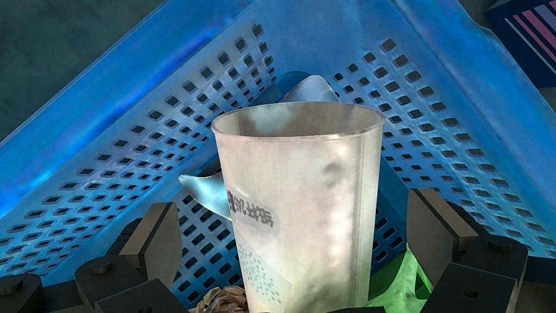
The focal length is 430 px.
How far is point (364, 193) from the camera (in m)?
0.165
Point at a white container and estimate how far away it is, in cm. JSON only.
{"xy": [320, 226], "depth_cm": 16.1}
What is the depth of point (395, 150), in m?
0.211
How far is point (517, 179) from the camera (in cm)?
14.9
